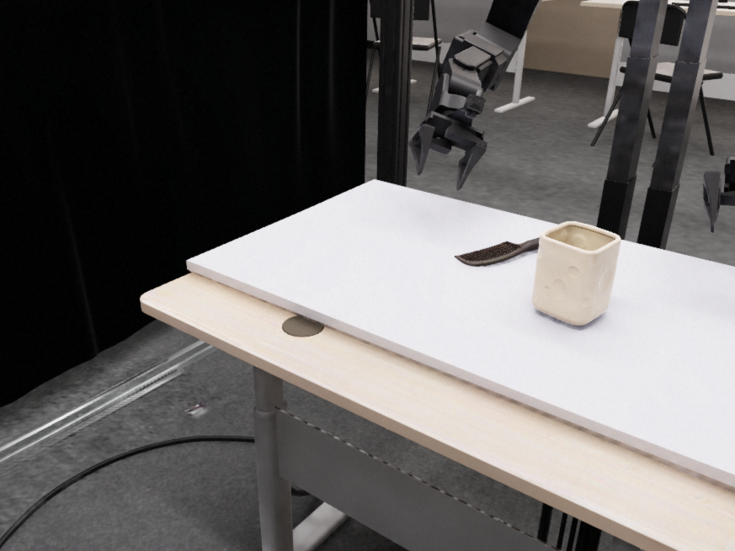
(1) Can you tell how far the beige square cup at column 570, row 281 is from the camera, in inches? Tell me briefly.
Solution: Approximately 34.1 in.
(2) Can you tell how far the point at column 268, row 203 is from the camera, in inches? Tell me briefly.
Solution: Approximately 89.2 in.
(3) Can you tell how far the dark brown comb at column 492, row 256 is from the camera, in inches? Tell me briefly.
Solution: Approximately 42.2 in.
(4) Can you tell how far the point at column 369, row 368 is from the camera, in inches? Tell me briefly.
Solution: Approximately 33.2 in.
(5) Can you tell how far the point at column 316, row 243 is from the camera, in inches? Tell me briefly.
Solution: Approximately 44.4 in.
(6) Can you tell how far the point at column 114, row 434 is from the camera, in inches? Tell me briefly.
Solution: Approximately 65.2 in.
